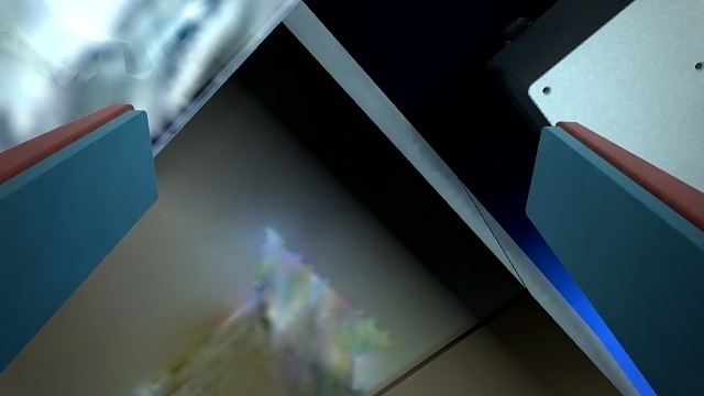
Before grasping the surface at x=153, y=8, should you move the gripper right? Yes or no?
no
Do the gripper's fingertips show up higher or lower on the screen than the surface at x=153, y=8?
lower
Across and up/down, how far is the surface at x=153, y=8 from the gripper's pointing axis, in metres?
left: 0.063 m, up: 0.026 m
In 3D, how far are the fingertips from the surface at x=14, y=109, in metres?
0.126 m
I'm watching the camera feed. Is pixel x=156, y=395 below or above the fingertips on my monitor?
below
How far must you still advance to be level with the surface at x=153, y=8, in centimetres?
5.9 cm
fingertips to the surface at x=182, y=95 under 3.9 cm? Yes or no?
no
